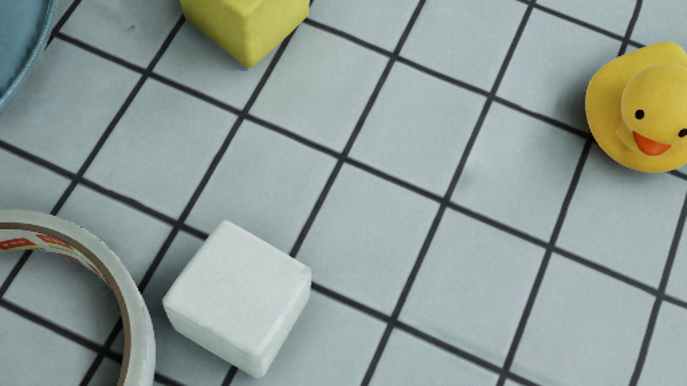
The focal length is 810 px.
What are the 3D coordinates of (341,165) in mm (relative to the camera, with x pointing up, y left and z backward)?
(10, 1, -284)

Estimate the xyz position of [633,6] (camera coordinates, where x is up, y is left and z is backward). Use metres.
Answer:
(0.074, -0.115, -0.320)

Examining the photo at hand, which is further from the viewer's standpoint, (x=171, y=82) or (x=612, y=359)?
(x=171, y=82)

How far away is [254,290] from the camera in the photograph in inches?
9.22

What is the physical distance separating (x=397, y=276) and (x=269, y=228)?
46mm

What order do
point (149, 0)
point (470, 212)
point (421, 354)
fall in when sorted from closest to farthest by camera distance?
point (421, 354)
point (470, 212)
point (149, 0)

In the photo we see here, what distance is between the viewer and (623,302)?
0.882 ft

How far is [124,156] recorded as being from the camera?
0.280 m

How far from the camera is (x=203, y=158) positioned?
281 mm

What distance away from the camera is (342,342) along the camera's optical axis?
0.847 ft

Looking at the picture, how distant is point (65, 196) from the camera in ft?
0.893

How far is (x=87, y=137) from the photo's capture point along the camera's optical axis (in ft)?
0.926

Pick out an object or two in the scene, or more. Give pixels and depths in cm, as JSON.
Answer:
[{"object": "white block", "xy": [234, 283], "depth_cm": 23.5}, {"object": "white tape roll", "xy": [63, 239], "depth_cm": 24.7}]

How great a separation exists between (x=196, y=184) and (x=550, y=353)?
130 mm

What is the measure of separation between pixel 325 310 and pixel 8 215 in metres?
0.103

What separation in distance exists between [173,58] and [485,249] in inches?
5.19

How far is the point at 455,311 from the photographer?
0.264m

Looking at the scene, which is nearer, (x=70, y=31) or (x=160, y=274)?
(x=160, y=274)
